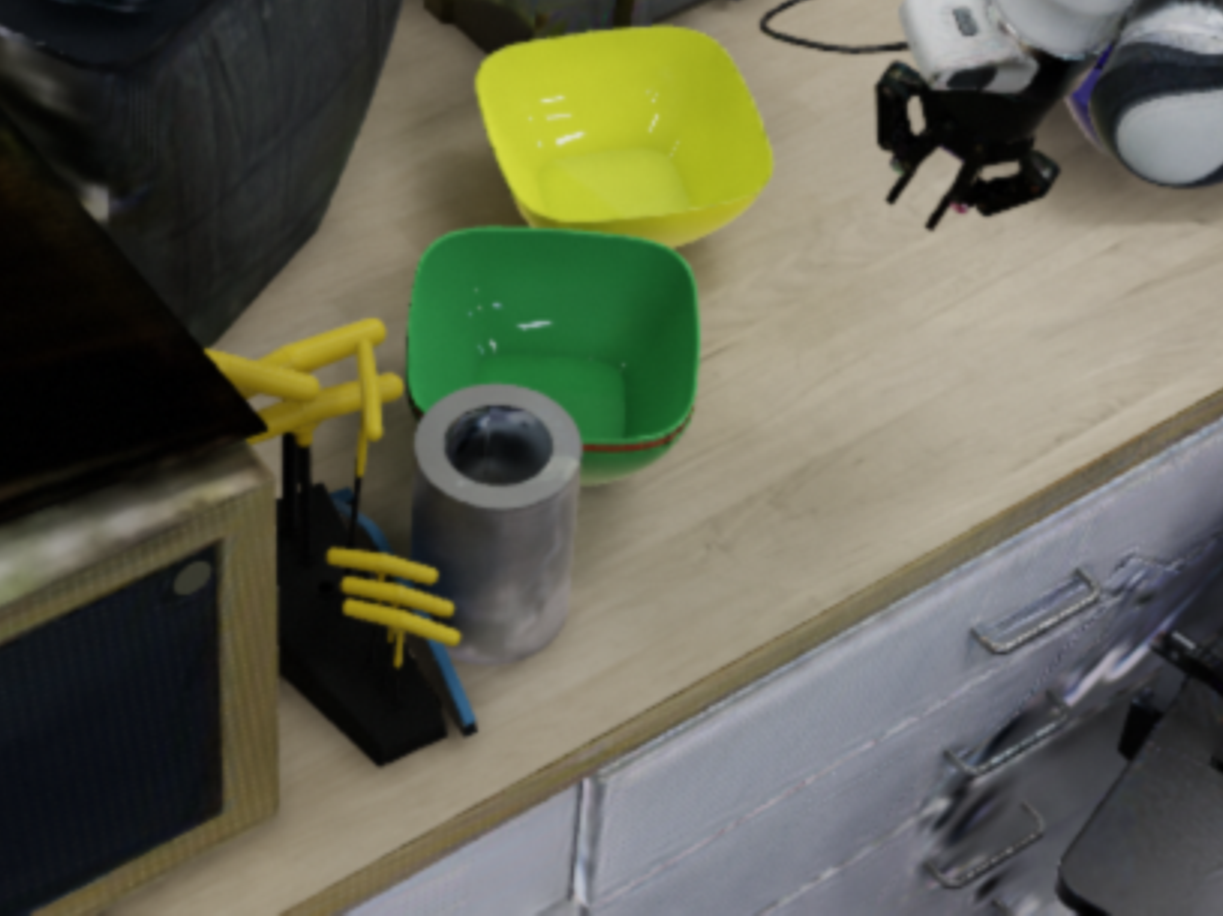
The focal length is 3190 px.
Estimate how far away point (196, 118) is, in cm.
207.3
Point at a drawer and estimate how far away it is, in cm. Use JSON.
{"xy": [887, 770], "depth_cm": 233.5}
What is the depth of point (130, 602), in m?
1.741
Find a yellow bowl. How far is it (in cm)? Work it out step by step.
Location: (605, 118)
Endpoints: (496, 162), (760, 118)
Size in pixels = sqrt((760 - 496)^2 + (162 - 118)^2) = 268 px
Actual size ≈ 19.7 cm
Distance = focal length * actual size / size in pixels = 3190 * 19.7 / 268 = 234.5 cm
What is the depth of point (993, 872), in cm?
258.9
